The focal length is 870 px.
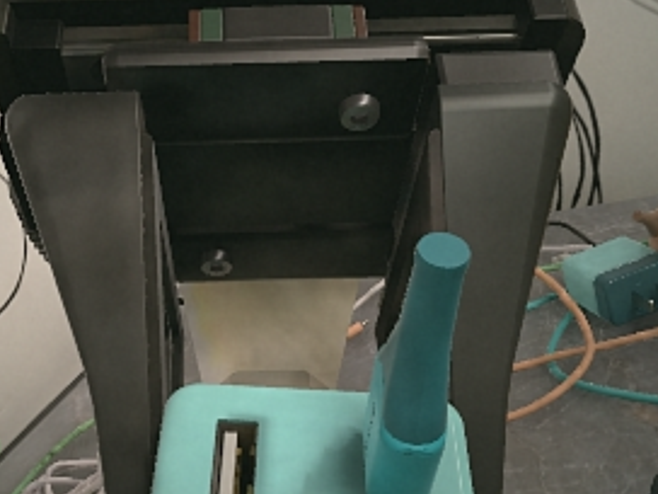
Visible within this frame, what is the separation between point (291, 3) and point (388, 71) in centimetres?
2.2

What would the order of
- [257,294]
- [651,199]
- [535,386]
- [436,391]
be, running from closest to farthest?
[436,391], [257,294], [535,386], [651,199]

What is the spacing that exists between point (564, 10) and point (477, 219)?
42mm

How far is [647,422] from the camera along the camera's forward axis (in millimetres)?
380

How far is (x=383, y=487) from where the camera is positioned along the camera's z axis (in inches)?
3.85

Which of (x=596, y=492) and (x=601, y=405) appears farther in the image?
(x=601, y=405)

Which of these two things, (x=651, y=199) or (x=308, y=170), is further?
(x=651, y=199)

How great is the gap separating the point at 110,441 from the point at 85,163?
41 millimetres

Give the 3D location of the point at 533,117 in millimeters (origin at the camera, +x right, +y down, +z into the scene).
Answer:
(30, -19, 134)

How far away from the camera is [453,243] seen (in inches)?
3.28

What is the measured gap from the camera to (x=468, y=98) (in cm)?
13.4

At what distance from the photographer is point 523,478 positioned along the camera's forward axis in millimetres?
367

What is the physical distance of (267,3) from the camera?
0.487ft

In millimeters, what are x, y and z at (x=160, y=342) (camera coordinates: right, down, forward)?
(-24, 14, 123)

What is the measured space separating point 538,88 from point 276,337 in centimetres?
10.7

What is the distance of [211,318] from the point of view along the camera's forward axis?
0.217 metres

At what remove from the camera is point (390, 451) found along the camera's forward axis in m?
0.093
